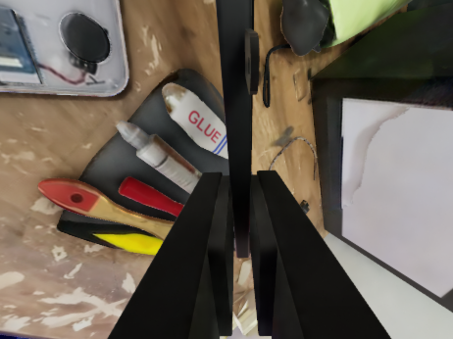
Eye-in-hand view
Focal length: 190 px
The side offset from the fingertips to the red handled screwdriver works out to 0.07 metres left.
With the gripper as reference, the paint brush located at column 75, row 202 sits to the left.
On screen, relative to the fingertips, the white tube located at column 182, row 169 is higher.
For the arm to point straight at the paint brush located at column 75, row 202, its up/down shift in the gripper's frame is 0.03 metres down.
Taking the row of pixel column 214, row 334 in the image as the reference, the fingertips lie above it.
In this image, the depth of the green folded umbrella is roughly 0.16 metres.
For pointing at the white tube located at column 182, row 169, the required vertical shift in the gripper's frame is down.
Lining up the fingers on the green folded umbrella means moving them 0.09 metres right and 0.11 metres up.
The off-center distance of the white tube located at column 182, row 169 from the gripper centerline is 0.05 metres left.
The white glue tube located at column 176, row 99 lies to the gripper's left.
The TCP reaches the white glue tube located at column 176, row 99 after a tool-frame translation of 0.05 metres left, 0.04 metres up and 0.10 metres forward.
